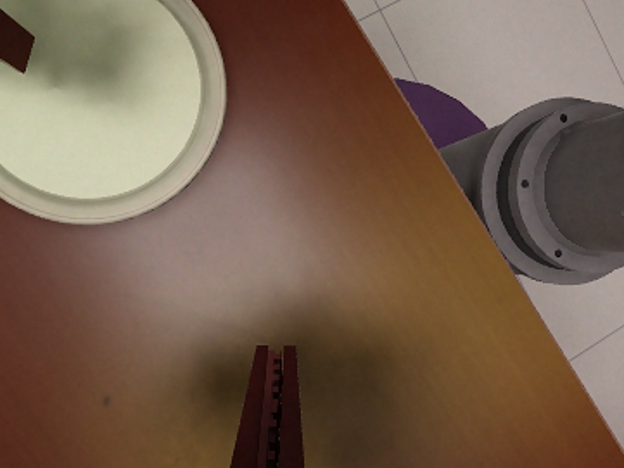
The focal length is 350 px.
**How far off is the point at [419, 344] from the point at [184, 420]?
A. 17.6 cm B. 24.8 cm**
A.

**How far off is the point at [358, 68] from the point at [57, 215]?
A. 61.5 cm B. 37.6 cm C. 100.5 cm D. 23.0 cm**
D.

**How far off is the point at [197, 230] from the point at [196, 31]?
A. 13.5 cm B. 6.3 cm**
A.

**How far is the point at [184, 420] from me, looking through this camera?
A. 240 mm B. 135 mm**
A.

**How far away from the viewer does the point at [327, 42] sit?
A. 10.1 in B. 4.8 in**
A.

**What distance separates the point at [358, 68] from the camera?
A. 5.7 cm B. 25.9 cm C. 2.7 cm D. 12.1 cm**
B.

